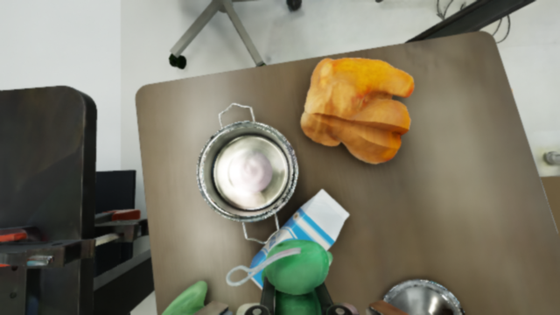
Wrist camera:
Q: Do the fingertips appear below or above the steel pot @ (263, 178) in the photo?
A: below
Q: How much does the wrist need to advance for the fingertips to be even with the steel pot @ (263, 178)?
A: 3 inches
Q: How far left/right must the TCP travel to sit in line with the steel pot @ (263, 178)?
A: 1 inch to the left
